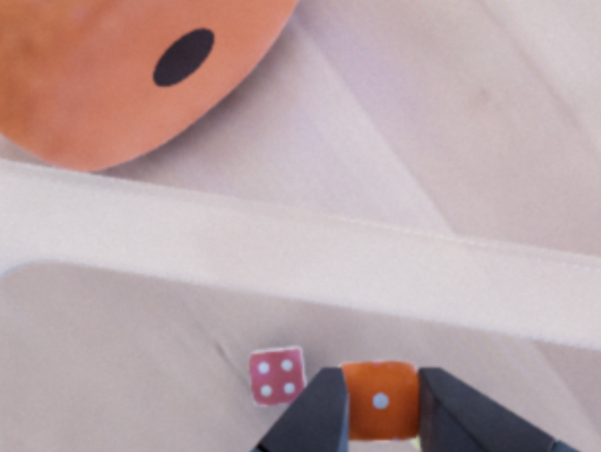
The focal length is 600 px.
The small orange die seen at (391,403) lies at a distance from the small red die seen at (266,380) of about 5.6 cm.
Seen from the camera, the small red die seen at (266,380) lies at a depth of 15.1 cm.
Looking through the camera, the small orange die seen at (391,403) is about 10.1 cm away.
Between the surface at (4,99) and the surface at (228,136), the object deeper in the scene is the surface at (228,136).
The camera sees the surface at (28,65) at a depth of 10.7 cm.
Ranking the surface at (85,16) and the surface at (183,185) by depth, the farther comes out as the surface at (183,185).
